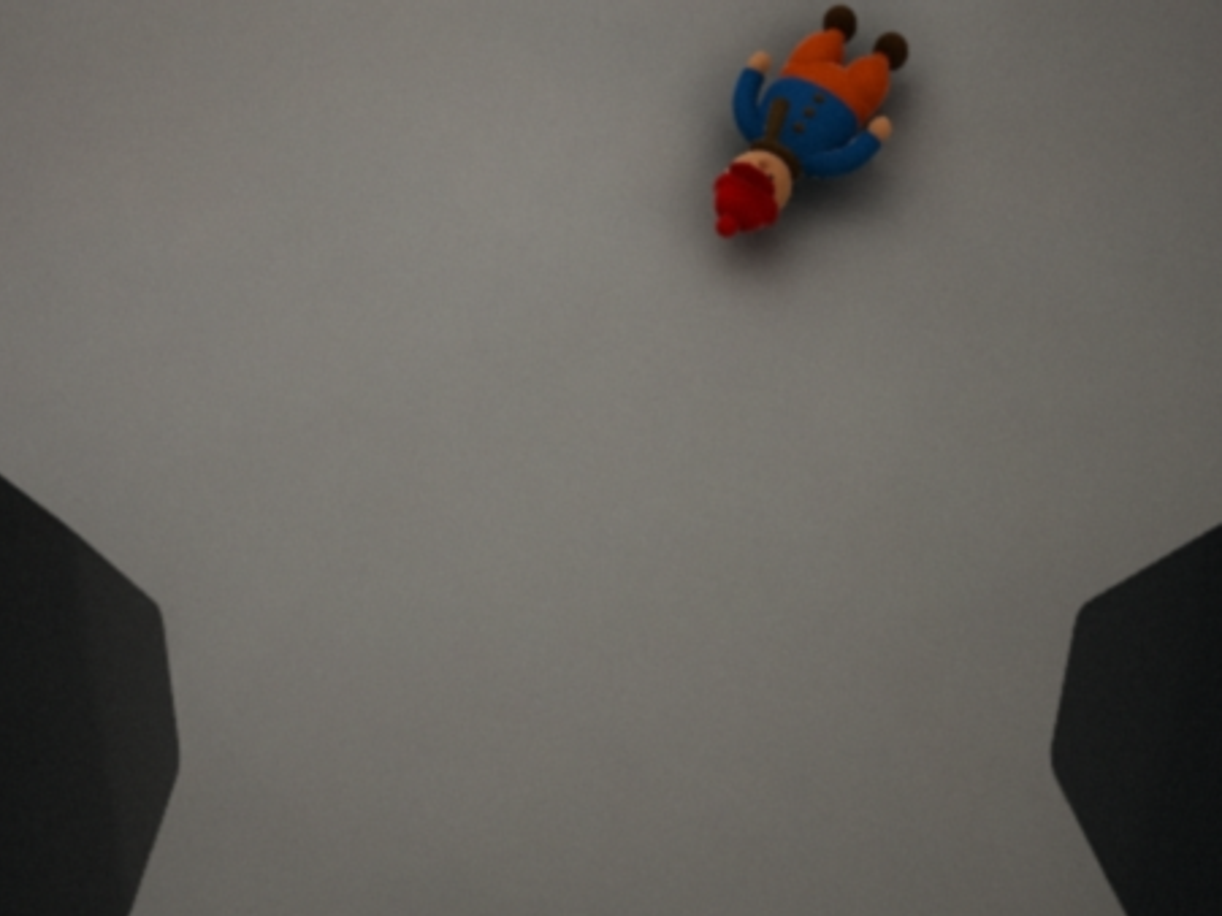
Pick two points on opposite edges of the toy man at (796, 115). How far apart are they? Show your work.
Actual size ≈ 2.2 cm
Endpoints: (757, 54), (836, 175)
Size in the image = √((836 - 757)² + (175 - 54)²) = 145 px
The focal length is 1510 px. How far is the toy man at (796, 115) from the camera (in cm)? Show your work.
Distance = focal length · actual size / size in the image = 1510 · 2.2 / 145 = 22.9 cm
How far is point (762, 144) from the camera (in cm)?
21.7
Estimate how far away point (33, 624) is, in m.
0.067
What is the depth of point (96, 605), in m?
0.076
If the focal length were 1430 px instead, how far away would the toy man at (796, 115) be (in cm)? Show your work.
Distance = focal length · actual size / size in the image = 1430 · 2.2 / 145 = 21.7 cm
